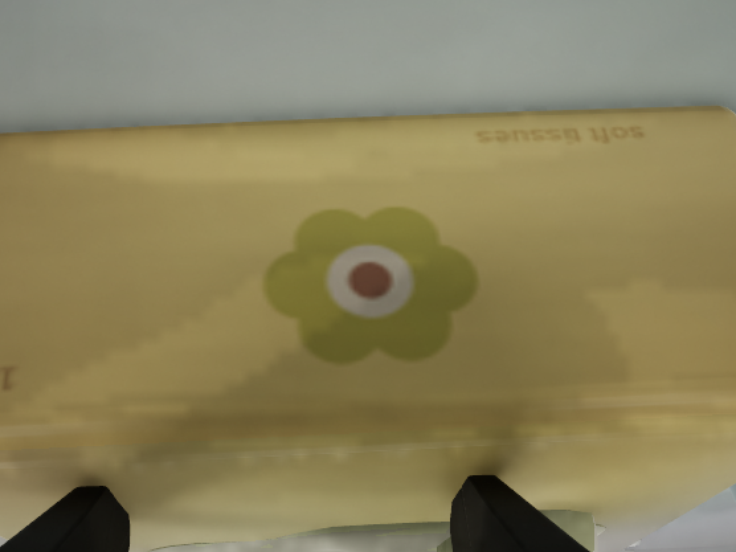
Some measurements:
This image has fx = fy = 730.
At what distance from the camera does the yellow tissue box seen at (330, 375) appear? [cm] Answer in a sentence.
Answer: I'd estimate 9.1 centimeters.
How far is the yellow tissue box seen at (330, 375) located from the spot at (575, 462)? [cm] Answer in a sentence.
Answer: I get 3.8 centimeters.
I need to know: is the spot at (246, 236) over 4 centimeters from the camera?
Answer: Yes.
Tell me the distance between the camera and the spot at (397, 137). [cm] Tell me briefly.
Answer: Roughly 10.8 centimeters from the viewpoint.
From where this photo was taken, how far away is the spot at (596, 317)? [cm] Tell me briefly.
Answer: Close to 9.6 centimeters.
What's the distance from my viewpoint to the spot at (355, 395)? [cm] Tell me briefly.
Answer: 9.0 centimeters.
Check whether the distance from the camera to the spot at (575, 462) is below 4 centimeters.
Answer: No.
